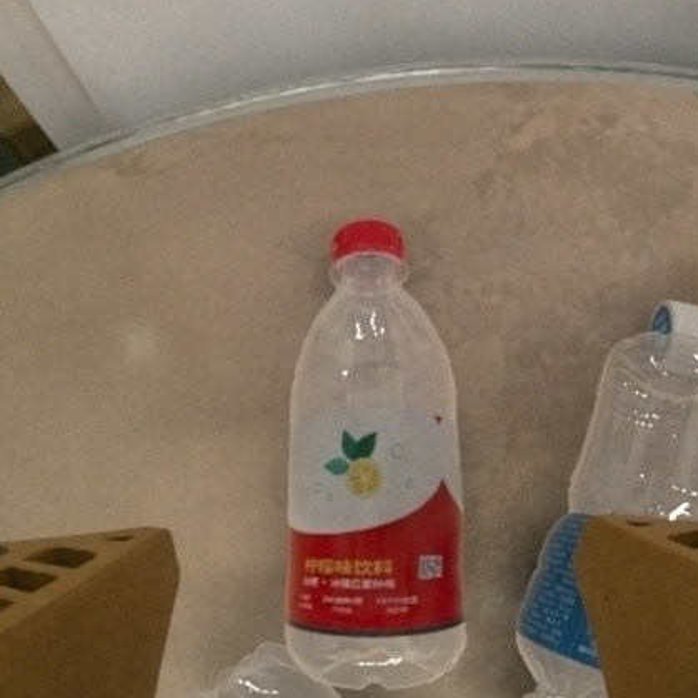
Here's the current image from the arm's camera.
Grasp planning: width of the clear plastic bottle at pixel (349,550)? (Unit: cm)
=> 5.6 cm
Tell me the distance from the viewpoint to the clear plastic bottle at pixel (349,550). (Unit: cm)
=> 12.8 cm
